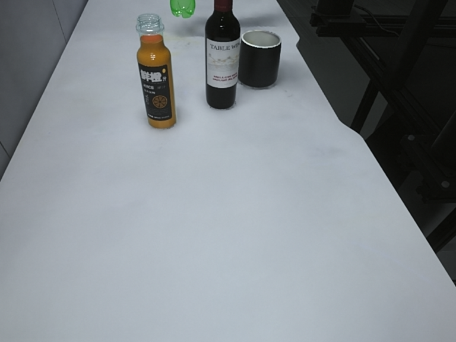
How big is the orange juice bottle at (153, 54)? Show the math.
Actual span ≈ 18.5 cm
Edges: (149, 13), (160, 128)
Span in the image = sqrt((160 - 149)^2 + (128 - 13)^2) = 116 px
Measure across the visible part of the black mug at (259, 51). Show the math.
Actual span ≈ 12.3 cm
Edges: (257, 87), (261, 30)
Span in the image = sqrt((261 - 257)^2 + (87 - 30)^2) = 57 px
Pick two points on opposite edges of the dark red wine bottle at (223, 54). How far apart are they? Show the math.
Actual span ≈ 6.0 cm
Edges: (204, 54), (239, 54)
Span in the image = 239 - 204 = 35 px
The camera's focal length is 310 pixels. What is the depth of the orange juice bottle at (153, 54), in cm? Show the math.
Depth = focal length * actual span / span in the image = 310 * 18.5 / 116 = 49.4 cm
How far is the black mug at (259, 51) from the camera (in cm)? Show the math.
Depth = focal length * actual span / span in the image = 310 * 12.3 / 57 = 66.9 cm
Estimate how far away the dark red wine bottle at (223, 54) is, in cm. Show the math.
Depth = focal length * actual span / span in the image = 310 * 6.0 / 35 = 53.1 cm
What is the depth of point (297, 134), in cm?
57.3
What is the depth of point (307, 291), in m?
0.374
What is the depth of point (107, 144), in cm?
53.2
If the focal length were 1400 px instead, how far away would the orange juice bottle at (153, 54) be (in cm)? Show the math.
Depth = focal length * actual span / span in the image = 1400 * 18.5 / 116 = 223.3 cm
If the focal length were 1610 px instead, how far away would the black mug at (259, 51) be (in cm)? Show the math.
Depth = focal length * actual span / span in the image = 1610 * 12.3 / 57 = 347.4 cm
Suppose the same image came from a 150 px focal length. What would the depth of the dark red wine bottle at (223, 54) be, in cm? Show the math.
Depth = focal length * actual span / span in the image = 150 * 6.0 / 35 = 25.7 cm
